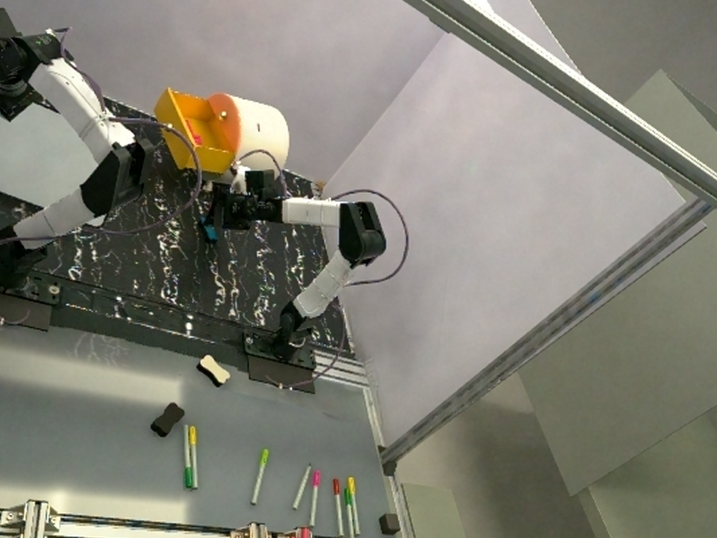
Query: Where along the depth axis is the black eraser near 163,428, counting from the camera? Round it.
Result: 4 ft.
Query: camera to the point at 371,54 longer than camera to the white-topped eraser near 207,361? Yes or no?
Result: Yes.
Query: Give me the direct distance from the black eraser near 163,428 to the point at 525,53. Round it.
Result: 3 ft.
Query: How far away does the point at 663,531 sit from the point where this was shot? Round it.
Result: 7 ft.
